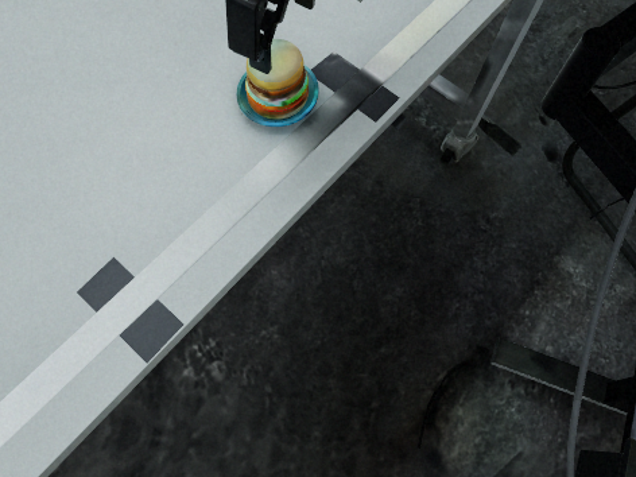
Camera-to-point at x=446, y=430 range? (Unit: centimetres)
The camera is 121.3 centimeters from the point at x=446, y=430.
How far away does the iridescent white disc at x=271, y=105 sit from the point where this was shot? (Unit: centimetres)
57.1 centimeters from the camera.
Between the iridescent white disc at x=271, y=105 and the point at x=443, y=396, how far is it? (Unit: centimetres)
Roughly 93.1 centimeters.
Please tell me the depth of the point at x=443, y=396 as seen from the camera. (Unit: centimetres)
124.2 centimeters, roughly.
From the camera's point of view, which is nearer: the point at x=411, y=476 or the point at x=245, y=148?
The point at x=245, y=148 sits closer.
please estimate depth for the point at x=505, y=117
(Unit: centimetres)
It's about 154.7 centimeters away.
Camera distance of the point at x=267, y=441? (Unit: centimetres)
I'd estimate 120.4 centimeters.
